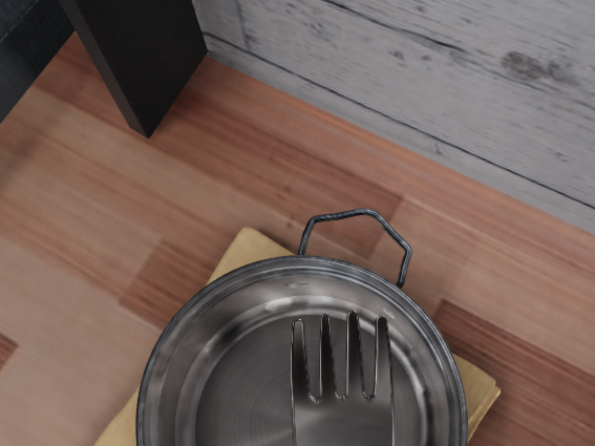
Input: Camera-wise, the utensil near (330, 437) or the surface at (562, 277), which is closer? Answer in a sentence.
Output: It's the utensil near (330, 437).
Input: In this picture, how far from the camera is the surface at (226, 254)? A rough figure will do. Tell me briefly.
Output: About 26 centimetres from the camera.
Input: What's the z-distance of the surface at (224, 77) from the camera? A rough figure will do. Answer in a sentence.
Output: I'd estimate 30 centimetres.
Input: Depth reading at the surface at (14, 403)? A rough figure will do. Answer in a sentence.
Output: The depth is 25 centimetres.
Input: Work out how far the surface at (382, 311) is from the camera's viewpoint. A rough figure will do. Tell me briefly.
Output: Roughly 23 centimetres.
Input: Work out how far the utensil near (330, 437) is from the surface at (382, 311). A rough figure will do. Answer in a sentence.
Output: That's roughly 7 centimetres.
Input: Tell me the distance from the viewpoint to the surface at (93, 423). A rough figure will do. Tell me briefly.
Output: Approximately 24 centimetres.
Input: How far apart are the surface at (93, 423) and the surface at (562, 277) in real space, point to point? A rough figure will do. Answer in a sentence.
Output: It's about 18 centimetres.
